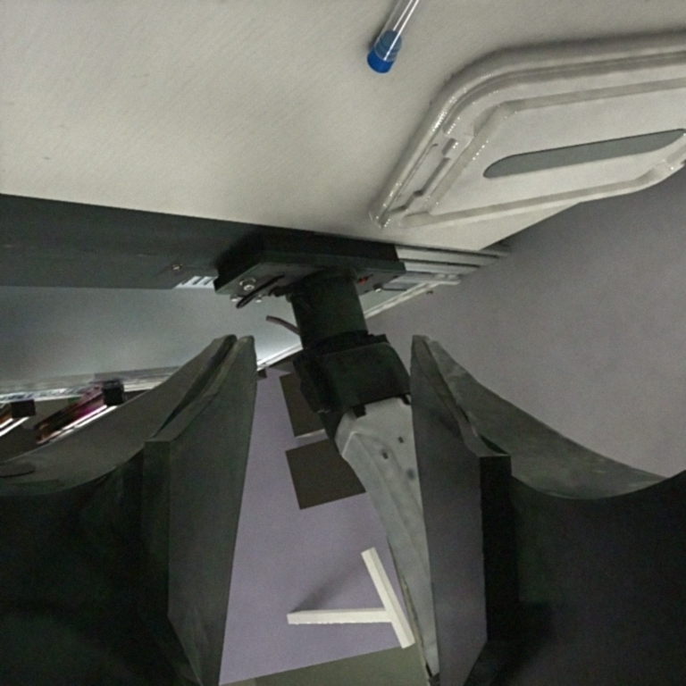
Q1. Would you say the blue capped test tube near 384,46 sits under 18 cm away from the camera?
A1. No

Q2. Looking from the camera, how much further away is the spot at pixel 636,461 than the spot at pixel 418,552 (cm)?
A2. 26.4 cm

Q3. Quick one: depth of the spot at pixel 676,436 (cm)?
A3. 69.0 cm

